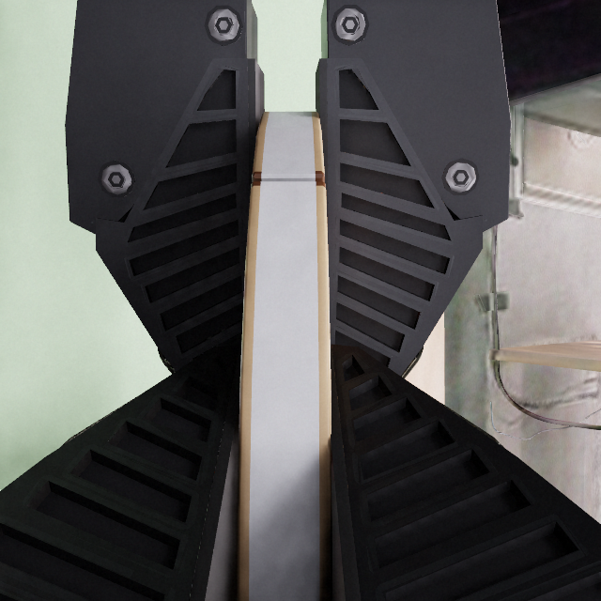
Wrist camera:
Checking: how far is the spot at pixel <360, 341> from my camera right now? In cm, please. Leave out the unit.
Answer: 10.0
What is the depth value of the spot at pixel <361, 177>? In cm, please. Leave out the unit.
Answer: 9.4
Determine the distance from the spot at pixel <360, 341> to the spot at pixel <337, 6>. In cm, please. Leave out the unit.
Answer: 5.1
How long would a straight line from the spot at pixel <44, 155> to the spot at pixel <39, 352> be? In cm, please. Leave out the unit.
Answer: 7.1
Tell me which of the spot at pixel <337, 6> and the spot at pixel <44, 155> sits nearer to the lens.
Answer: spot at pixel <337, 6>
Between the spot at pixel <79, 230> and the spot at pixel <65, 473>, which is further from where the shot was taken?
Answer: spot at pixel <79, 230>
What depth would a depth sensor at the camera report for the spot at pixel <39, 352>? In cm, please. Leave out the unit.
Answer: 22.0
